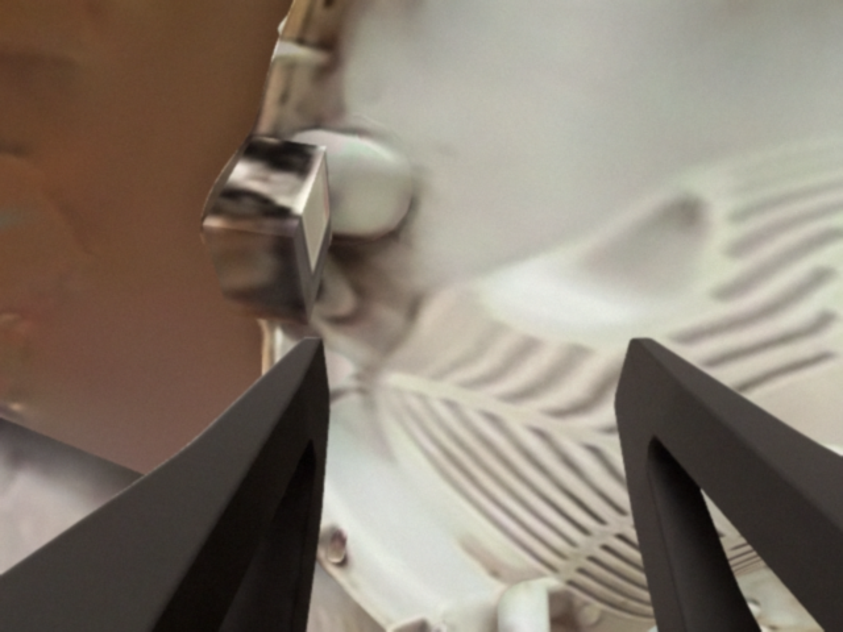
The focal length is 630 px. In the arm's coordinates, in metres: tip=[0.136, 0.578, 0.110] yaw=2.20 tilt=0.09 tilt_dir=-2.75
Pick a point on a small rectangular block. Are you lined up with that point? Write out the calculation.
Small rectangular block: pixel (286, 181)
Going straight down, the gripper lands at: (445, 178)
Gap right in the picture ≈ -0.036 m
Gap up in the picture ≈ 0.008 m
Picture right, in the arm's axes = (cos(yaw), sin(yaw)) = (cos(2.20), sin(2.20)) = (-0.589, 0.808)
Picture up, in the arm's axes = (-sin(yaw), cos(yaw)) = (-0.808, -0.589)
Move = gap right × picture right + gap up × picture up = -0.036 × (-0.589, 0.808) + 0.008 × (-0.808, -0.589) = (0.015, -0.034) m
New position = tip + move = (0.136, 0.578) + (0.015, -0.034) = (0.151, 0.544) m
Distance to move = √(0.015² + (-0.034)²) = 0.037 m
Lined up (within 0.02 m)? 0.037 ≥ 0.02, so no
